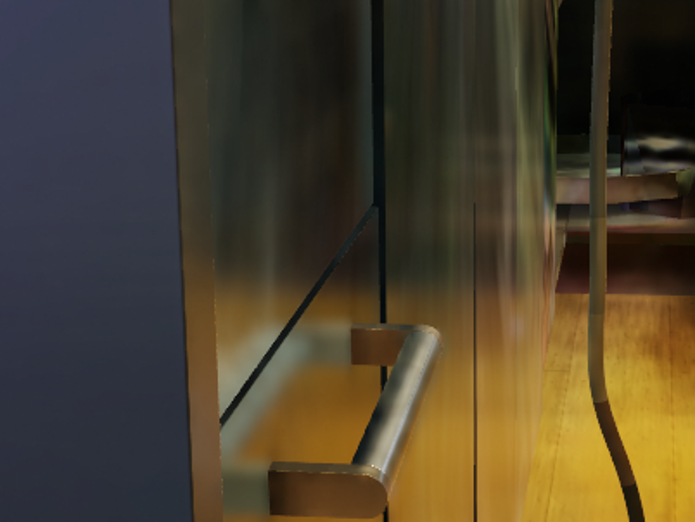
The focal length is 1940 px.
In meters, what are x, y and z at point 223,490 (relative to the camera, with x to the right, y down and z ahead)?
(-0.032, 0.059, 0.500)

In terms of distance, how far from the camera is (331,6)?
0.668m

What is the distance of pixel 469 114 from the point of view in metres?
1.155

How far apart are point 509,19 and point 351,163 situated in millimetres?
796

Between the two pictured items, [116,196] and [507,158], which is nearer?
[116,196]

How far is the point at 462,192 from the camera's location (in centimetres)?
112.2

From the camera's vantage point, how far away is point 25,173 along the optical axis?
449 mm

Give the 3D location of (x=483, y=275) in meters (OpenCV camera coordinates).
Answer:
(0.090, 0.010, 1.277)

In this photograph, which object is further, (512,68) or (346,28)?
(512,68)

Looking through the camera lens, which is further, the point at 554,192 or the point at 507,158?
the point at 554,192

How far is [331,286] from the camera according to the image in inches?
26.27

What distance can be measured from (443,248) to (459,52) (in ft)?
0.414

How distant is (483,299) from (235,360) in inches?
30.32

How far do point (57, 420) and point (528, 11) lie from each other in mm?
1298

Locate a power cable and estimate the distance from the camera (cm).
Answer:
(597, 254), 99.1 cm

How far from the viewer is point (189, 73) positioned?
44.9cm

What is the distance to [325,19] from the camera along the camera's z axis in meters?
0.657

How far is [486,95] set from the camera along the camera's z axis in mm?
1284
